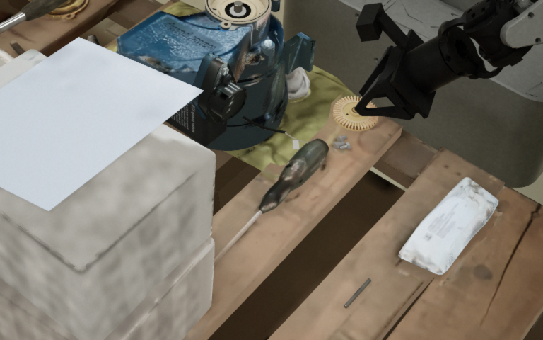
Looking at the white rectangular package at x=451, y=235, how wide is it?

It measures about 58 mm.

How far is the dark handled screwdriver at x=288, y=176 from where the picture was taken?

Approximately 1153 mm.

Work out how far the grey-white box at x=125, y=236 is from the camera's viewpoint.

The camera is 808 mm from the grey-white box at x=125, y=236.

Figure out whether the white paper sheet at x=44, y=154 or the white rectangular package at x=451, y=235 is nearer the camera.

The closer one is the white paper sheet.

